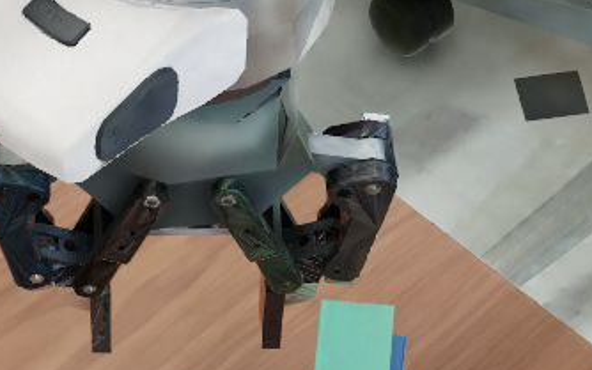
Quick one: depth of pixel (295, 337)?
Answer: Around 95.7 cm.
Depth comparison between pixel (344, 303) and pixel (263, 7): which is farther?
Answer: Looks like pixel (344, 303).
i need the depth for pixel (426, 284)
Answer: Roughly 97.7 cm from the viewpoint.
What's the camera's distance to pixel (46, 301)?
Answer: It's roughly 96.6 cm from the lens.
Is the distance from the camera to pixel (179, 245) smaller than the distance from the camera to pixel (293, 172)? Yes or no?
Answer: No.
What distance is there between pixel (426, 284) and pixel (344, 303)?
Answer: approx 11.9 cm
